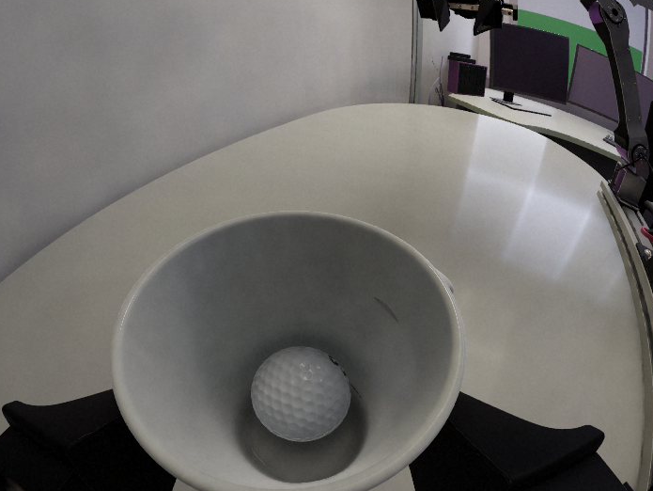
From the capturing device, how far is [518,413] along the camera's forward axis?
0.16 metres

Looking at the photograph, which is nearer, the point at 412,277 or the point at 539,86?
the point at 412,277

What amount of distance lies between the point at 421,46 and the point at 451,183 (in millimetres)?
927

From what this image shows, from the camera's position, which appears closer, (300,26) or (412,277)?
(412,277)

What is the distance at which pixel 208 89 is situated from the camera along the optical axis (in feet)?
1.86

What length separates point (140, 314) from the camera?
61mm

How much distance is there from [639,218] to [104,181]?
42.48 inches

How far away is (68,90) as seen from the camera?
0.31 metres

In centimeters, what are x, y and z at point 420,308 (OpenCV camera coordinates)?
(2.6, 1.7, 7.4)

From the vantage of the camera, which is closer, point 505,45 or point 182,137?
point 182,137

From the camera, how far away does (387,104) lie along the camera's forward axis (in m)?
0.99

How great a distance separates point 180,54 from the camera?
46.8 cm

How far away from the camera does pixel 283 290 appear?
0.11 metres

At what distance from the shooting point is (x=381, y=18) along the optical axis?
84.2cm

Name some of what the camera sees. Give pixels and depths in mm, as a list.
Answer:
- white golf ball (304, 406): 91 mm

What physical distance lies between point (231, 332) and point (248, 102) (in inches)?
28.88

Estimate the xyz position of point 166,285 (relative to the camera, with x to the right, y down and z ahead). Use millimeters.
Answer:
(-47, 12, 73)

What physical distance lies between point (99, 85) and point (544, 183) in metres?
0.93
